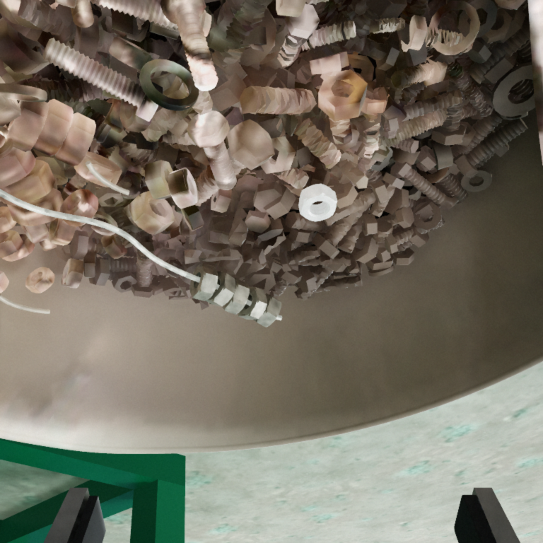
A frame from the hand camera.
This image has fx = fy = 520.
<question>Q: in the gripper frame, how should the end effector translate to align with the white hex nut at pixel <318, 189>? In cm, please.</question>
<answer>right 1.5 / up 4.3</answer>
<question>How would the gripper need to translate, in its own coordinates, for its tips to touch pixel <73, 193>? In cm, please.</question>
<answer>left 7.7 / up 4.0 / forward 10.8</answer>
<question>Pixel <428, 342>, relative to the gripper: left side or right side?</question>
<answer>right</answer>
<question>Which way to pixel <3, 30> from the tool tip, left or right?</question>
<answer>left</answer>
<question>Tell me the along-axis distance from the gripper's tips to the white hex nut at pixel <318, 189>. In cm, please. Digits only.</question>
<answer>10.3</answer>
<question>Estimate how much forward motion is left before the fingertips come level with pixel <428, 342>. In cm, please. Digits only.</question>
<answer>14.3</answer>
